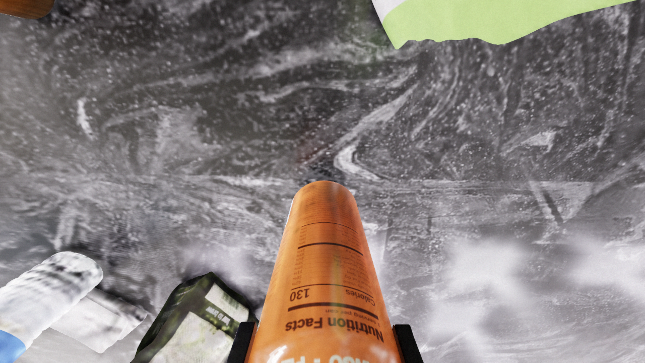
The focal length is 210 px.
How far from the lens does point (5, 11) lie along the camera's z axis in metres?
0.148

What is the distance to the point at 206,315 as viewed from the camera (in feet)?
0.868

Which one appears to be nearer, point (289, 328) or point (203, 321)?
point (289, 328)

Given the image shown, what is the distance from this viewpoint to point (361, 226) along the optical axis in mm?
156

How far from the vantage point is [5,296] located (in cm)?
21.5

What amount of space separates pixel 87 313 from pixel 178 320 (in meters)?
0.168

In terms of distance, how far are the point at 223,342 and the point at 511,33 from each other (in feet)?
1.187

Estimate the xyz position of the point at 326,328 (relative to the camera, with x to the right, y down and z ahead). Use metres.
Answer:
(0.001, 0.053, 0.074)

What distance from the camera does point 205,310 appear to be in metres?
0.265

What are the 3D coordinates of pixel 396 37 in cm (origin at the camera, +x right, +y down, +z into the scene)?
(5.8, -11.3, 16.1)

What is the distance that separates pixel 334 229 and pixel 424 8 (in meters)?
0.127

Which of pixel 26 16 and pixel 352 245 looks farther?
pixel 26 16

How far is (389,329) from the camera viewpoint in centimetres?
8.8

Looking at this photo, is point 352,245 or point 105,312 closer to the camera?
point 352,245

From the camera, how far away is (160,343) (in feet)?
0.748

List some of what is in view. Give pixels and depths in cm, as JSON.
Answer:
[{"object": "small water bottle", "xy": [53, 292], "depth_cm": 23.6}]

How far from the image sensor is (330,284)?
91mm

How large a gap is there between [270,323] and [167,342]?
9.78 inches
